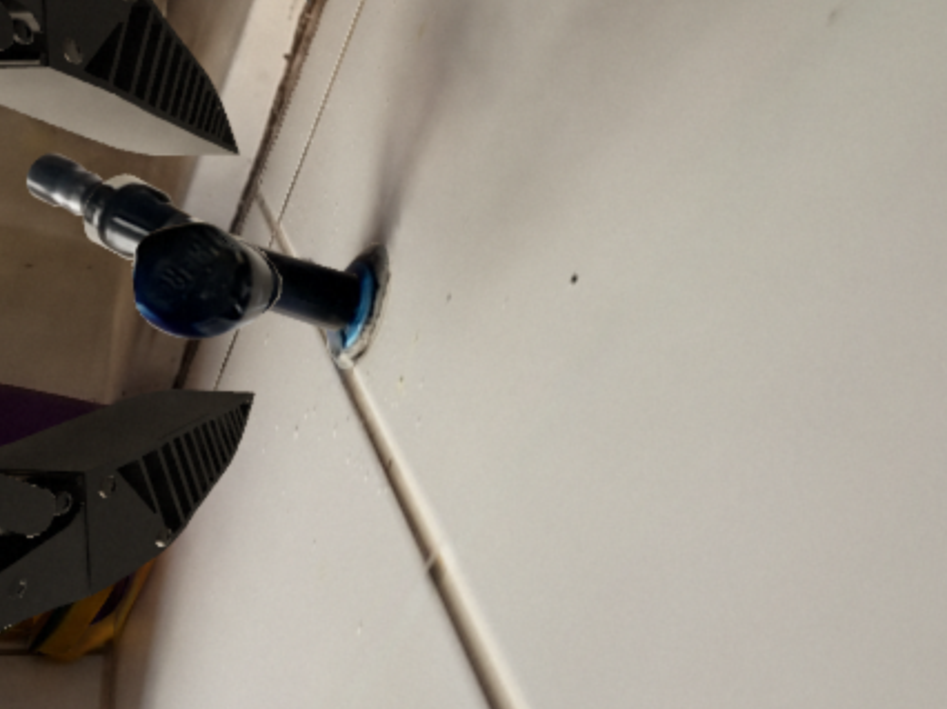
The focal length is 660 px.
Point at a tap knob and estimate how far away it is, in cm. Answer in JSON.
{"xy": [216, 276], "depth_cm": 16.0}
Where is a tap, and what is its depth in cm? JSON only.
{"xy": [354, 323], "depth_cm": 22.3}
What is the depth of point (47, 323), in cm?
58.1
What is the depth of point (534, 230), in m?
0.157
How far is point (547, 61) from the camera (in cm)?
17.2
